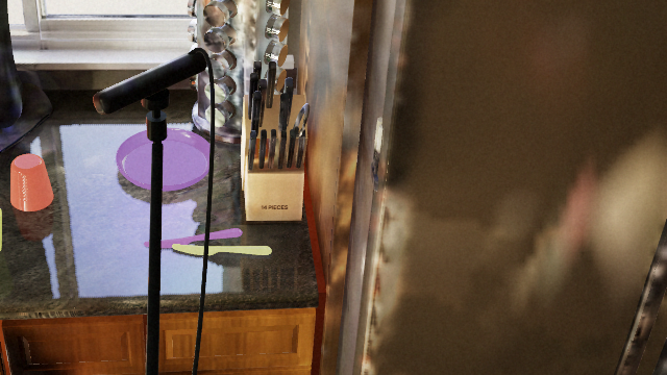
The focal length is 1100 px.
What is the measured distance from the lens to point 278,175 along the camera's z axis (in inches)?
75.94

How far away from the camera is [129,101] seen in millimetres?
1432

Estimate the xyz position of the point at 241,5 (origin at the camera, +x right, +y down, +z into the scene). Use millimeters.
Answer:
(-168, -331, 1995)

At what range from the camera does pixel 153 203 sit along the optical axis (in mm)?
1468

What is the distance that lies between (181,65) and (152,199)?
0.186 m

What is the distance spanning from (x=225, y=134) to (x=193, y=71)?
2.210ft

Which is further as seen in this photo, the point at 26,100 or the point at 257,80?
the point at 26,100

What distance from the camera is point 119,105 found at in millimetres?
1422

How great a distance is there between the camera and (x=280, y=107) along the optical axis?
1804 mm

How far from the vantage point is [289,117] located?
1.877 m

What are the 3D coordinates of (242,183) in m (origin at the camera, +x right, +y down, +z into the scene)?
(-0.171, -0.007, 2.054)

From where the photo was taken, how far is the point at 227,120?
6.994 ft

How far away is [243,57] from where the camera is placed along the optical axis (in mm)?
2063

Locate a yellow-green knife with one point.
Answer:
(267,251)

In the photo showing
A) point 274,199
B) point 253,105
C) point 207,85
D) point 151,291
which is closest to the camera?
point 151,291

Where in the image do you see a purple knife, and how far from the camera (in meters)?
[169,245], 1.926 meters

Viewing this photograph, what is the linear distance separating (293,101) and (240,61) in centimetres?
19.6

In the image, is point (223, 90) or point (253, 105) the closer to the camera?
point (253, 105)

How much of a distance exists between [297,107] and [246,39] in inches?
7.91

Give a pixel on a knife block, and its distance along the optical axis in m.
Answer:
(273, 160), 1.908 m

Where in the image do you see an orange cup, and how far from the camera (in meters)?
[27, 176], 1.937 meters
